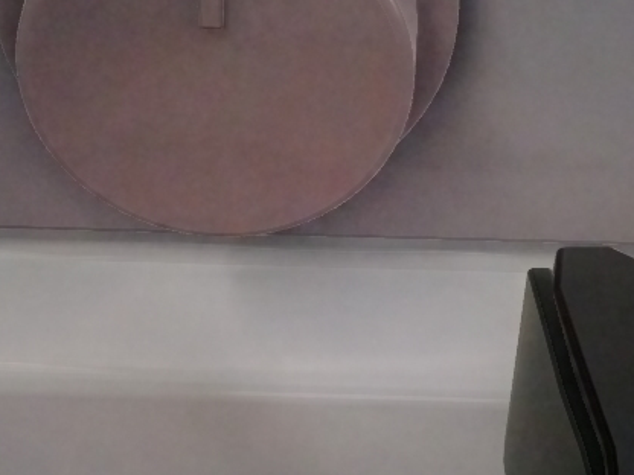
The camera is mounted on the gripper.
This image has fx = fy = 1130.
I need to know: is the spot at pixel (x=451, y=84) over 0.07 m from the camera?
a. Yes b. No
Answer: a
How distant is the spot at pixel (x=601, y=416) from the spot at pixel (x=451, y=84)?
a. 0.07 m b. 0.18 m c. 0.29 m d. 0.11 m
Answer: a
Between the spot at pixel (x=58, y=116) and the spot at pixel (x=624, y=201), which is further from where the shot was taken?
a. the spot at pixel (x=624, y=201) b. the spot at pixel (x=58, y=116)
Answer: a
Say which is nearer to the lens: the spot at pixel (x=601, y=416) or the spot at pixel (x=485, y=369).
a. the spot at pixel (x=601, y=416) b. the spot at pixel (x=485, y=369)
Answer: a
